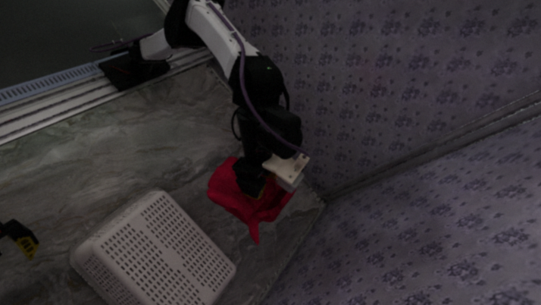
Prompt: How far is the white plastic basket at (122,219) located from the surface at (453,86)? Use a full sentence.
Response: As the crow flies, the white plastic basket at (122,219) to the surface at (453,86) is 0.862 m.

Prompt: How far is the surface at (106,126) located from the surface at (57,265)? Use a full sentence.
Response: As the crow flies, the surface at (106,126) to the surface at (57,265) is 0.366 m.

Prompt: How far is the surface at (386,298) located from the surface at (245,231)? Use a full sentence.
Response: As the crow flies, the surface at (386,298) to the surface at (245,231) is 0.472 m.

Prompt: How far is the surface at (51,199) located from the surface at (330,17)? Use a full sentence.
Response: As the crow flies, the surface at (51,199) to the surface at (330,17) is 0.850 m.

